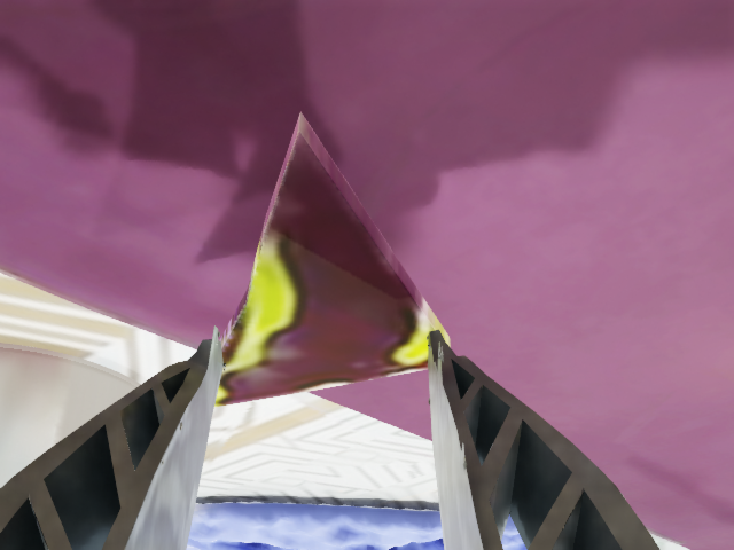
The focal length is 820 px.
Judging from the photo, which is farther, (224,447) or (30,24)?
(224,447)

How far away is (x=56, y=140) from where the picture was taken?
5.41 inches

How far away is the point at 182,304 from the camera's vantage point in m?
0.182

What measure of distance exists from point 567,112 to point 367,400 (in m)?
0.115

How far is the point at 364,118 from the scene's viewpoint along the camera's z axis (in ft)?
0.438

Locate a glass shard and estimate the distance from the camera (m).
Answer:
(330,256), 0.105 m

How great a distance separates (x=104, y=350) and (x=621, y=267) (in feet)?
0.405

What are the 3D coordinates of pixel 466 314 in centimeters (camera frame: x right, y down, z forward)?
(2.3, 0.9, 18.7)

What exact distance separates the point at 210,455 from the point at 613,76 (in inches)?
7.28

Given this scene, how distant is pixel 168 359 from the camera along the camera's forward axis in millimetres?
207

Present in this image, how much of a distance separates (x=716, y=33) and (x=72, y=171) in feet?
0.350

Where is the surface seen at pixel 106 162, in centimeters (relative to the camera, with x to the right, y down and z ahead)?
(-4.5, -2.0, 14.2)

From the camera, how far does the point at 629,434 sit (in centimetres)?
24.8

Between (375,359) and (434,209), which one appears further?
(434,209)

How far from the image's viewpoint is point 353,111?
13.2cm

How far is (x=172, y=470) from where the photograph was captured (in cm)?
9.5

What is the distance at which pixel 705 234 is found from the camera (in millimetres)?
161

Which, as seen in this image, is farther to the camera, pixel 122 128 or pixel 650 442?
pixel 650 442
